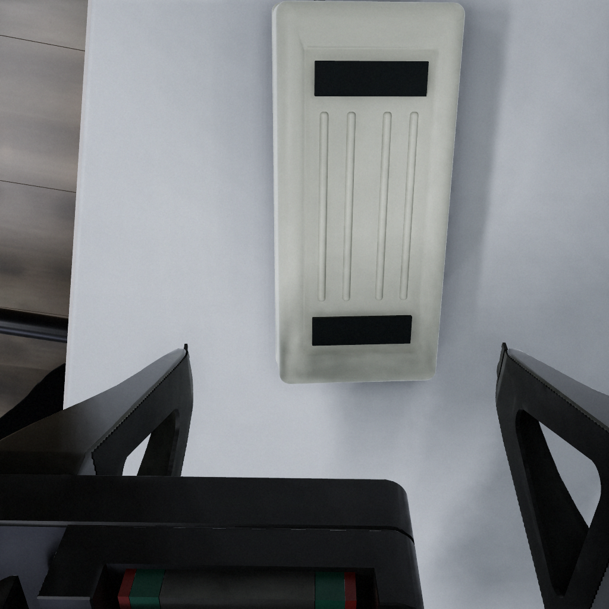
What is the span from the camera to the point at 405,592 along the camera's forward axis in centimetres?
7.8

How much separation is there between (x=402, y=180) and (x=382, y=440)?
116 mm

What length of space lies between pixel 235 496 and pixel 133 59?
15.9 cm

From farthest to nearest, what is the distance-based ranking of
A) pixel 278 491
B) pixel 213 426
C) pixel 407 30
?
pixel 213 426, pixel 407 30, pixel 278 491

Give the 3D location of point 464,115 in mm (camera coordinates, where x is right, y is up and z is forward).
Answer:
(54, 63, 217)

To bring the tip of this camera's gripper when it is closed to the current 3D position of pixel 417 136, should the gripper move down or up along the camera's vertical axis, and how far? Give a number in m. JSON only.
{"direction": "up", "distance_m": 0.064}

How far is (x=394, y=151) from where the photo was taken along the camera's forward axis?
181 mm

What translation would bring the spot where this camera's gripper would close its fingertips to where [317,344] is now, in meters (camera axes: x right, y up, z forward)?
(-0.006, 0.005, 0.024)

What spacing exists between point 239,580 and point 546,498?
9.4cm

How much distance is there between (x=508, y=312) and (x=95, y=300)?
0.499ft

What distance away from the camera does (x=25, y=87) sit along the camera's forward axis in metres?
0.909

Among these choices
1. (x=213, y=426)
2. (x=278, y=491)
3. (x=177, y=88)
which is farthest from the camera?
(x=213, y=426)

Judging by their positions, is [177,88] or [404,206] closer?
[404,206]

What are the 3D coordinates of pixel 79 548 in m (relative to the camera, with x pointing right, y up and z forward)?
(-0.029, -0.032, 0.084)

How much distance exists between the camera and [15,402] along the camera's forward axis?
107.5 cm

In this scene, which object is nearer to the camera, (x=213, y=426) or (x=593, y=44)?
(x=593, y=44)

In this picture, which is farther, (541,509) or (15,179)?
(15,179)

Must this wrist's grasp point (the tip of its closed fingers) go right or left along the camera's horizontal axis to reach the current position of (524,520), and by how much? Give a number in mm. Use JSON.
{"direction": "right", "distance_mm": 41}

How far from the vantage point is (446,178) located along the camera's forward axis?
184 mm

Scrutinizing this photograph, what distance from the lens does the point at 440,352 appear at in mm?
246

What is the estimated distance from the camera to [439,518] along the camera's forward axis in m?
0.274

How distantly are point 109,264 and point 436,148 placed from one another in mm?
118

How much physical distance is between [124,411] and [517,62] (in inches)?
6.69

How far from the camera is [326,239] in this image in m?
0.188

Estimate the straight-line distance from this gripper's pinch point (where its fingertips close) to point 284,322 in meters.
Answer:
0.031

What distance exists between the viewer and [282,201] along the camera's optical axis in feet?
0.604

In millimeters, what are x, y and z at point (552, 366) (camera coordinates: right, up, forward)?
(97, -24, 252)
